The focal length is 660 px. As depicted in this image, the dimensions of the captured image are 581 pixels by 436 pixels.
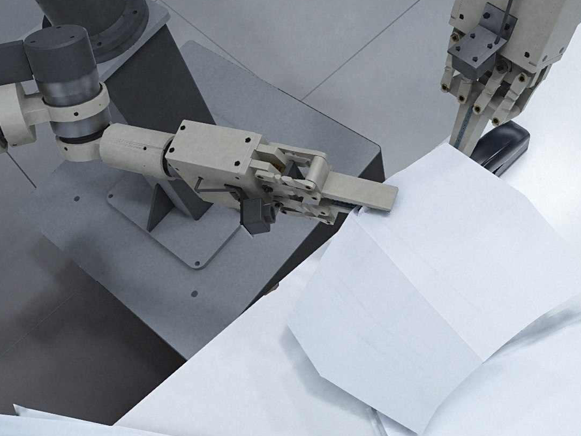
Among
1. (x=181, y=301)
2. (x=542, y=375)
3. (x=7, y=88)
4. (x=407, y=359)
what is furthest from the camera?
(x=181, y=301)

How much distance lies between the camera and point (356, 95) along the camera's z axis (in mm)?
1608

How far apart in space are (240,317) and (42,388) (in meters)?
0.944

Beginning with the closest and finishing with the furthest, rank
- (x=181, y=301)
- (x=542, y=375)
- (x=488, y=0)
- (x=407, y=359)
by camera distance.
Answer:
(x=488, y=0), (x=407, y=359), (x=542, y=375), (x=181, y=301)

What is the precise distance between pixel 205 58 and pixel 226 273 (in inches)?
19.32

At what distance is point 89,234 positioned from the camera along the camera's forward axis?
1.208 metres

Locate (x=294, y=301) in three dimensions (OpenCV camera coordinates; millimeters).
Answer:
(4, 80, 636)

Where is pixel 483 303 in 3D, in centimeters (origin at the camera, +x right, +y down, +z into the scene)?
(14.3, 6.4, 49.0)

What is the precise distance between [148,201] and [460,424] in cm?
79.2

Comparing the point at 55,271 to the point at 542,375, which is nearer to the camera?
the point at 542,375

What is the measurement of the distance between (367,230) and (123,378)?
3.290 feet

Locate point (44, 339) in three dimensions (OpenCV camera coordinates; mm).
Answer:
(-542, 267, 1464)

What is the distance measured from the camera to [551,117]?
0.674 meters

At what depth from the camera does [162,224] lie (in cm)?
117.5

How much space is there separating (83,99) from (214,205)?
1.859 feet

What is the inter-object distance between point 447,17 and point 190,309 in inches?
40.81

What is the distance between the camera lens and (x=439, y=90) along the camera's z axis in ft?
5.140

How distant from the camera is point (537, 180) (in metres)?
0.644

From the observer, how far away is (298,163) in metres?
0.554

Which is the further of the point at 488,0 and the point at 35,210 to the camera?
the point at 35,210

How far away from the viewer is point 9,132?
604mm

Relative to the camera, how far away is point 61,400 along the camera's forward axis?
1.389 m

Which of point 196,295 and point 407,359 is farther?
point 196,295
